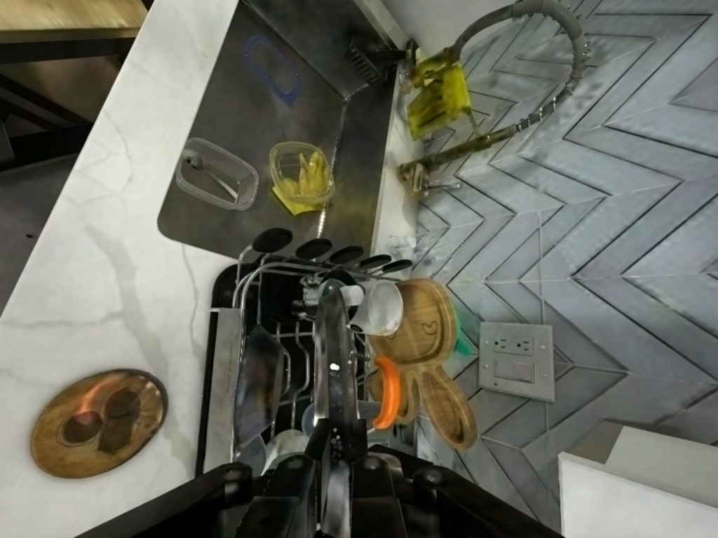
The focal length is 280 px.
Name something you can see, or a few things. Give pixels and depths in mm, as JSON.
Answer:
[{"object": "metallic dish", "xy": [256, 403], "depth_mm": 269}, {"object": "clear plastic container", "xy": [226, 164], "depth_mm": 613}, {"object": "blue plastic lid", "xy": [289, 97], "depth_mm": 776}, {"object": "round coaster", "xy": [87, 447], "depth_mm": 279}]

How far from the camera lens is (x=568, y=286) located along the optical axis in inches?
19.23

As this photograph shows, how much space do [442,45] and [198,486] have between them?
1.087m

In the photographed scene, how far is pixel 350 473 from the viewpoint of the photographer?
92 millimetres

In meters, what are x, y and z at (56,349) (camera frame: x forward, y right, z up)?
(0.275, -0.301, -0.081)

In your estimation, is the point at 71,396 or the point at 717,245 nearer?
the point at 71,396

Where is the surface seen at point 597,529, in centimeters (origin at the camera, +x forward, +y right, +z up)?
(16.5, 14.2, -15.6)

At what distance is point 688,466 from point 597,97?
24.62 inches

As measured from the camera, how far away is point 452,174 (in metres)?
0.733

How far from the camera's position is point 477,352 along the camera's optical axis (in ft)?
1.843

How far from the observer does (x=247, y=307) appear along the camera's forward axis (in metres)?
0.409

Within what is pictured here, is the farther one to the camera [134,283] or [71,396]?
[134,283]

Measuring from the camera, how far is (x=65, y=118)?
0.954 meters

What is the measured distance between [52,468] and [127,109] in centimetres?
38.6

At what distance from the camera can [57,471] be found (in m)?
0.264

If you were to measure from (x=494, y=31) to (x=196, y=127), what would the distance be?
833 mm

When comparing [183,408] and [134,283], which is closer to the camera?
[134,283]

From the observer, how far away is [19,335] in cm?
25.9
